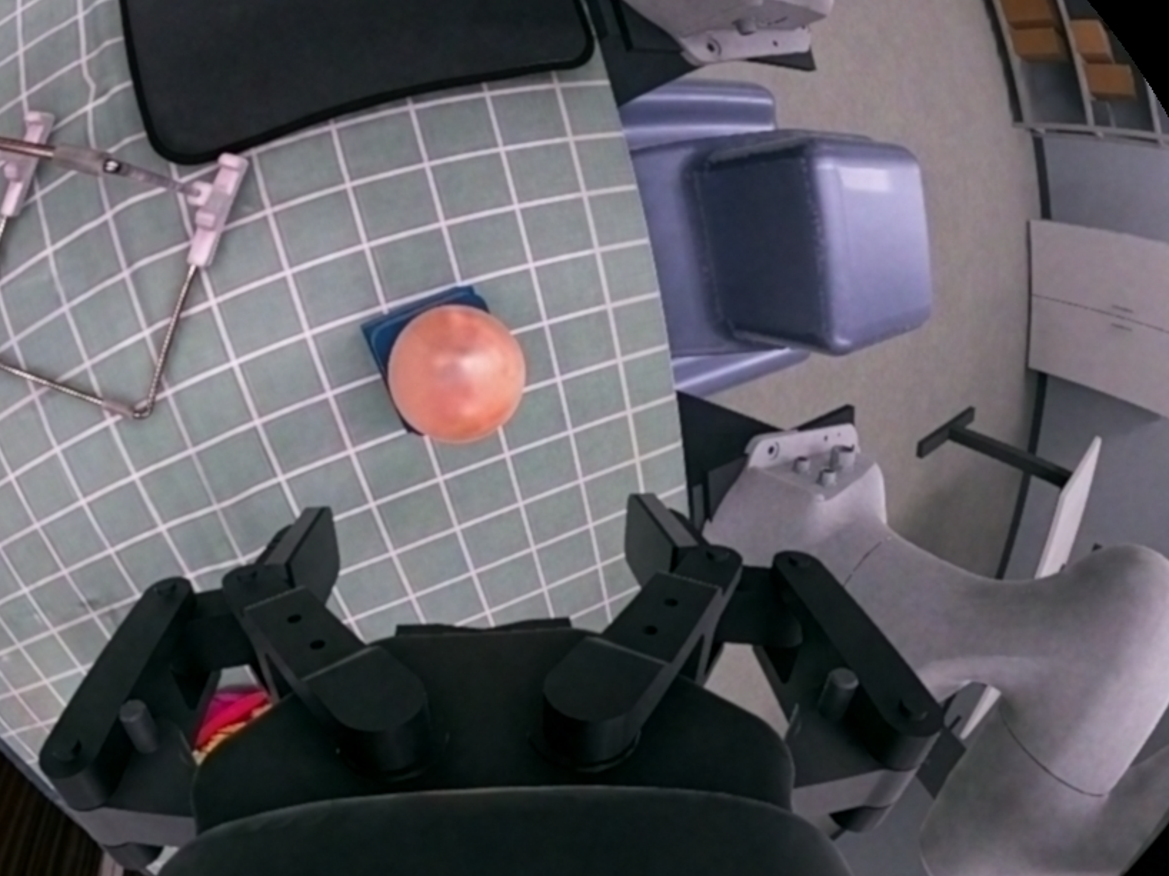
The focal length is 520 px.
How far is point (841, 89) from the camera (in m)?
1.05
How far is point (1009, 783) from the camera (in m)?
0.16
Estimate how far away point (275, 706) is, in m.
0.07
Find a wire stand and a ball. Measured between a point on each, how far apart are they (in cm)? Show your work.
Wire stand: at (27, 153), depth ≈ 8.8 cm
Ball: at (445, 380), depth ≈ 20.1 cm
Gap in the image plane ≈ 14.3 cm
Depth gap = 20.1 − 8.8 = 11.3 cm
Straight-line distance = √(gap in the image plane² + depth gap²) = √(14.3² + 11.3²) = 18.2 cm
